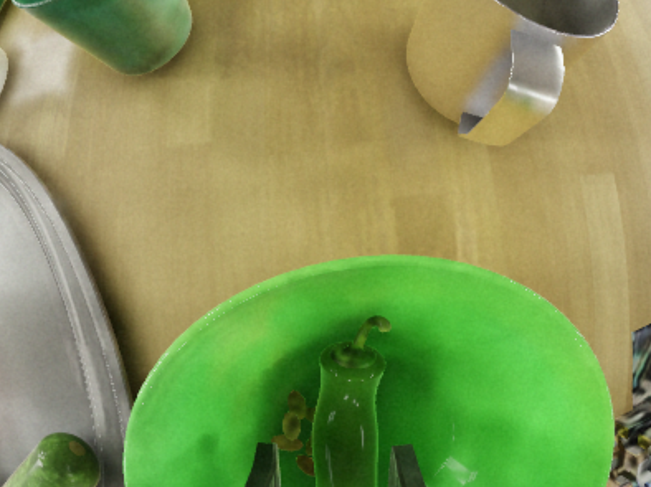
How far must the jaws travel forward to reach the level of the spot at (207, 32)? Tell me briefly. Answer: About 0.074 m along the axis.
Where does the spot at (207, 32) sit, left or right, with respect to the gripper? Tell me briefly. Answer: Confirmed: left.
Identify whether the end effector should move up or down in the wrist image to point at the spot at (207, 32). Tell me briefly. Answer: Needs to go up.
